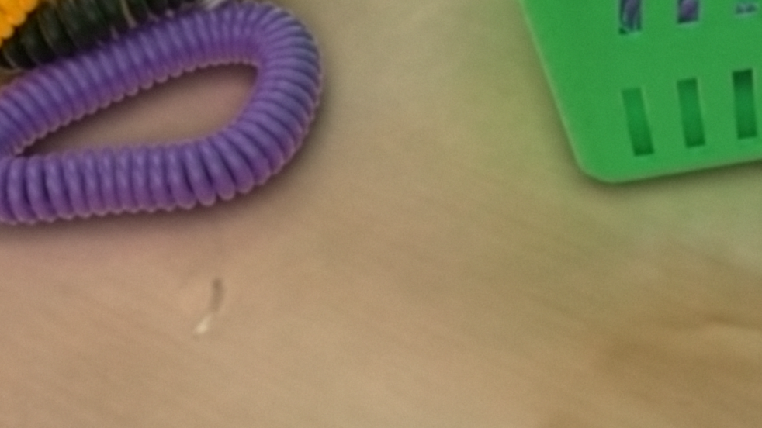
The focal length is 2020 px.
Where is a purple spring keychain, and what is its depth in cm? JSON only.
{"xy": [292, 81], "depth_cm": 29.5}
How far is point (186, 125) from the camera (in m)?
0.305
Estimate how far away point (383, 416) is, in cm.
25.8
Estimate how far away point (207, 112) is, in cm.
30.7
